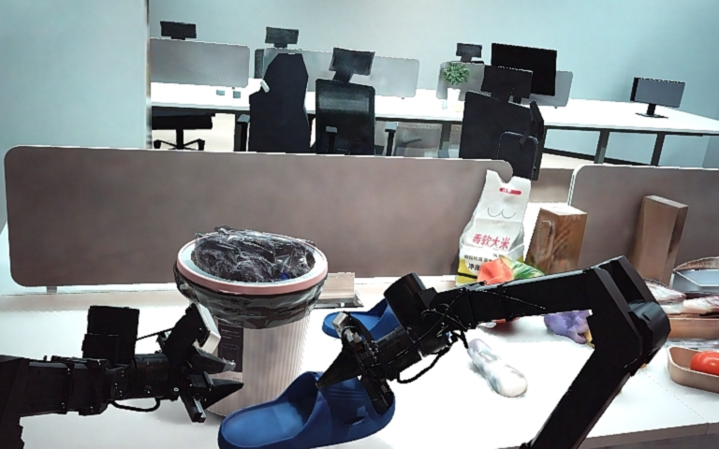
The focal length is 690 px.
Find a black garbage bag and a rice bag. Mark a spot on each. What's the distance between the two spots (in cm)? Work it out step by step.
Black garbage bag: at (286, 304), depth ≈ 108.5 cm
Rice bag: at (497, 217), depth ≈ 173.8 cm
Offset in the image plane ≈ 48.8 cm
Depth offset = 173.8 − 108.5 = 65.3 cm
Straight-line distance = √(offset in the image plane² + depth offset²) = √(48.8² + 65.3²) = 81.5 cm
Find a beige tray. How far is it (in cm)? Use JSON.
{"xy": [711, 383], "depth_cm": 140.7}
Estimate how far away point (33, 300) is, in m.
1.50
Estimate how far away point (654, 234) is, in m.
1.89
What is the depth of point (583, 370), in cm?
83.2
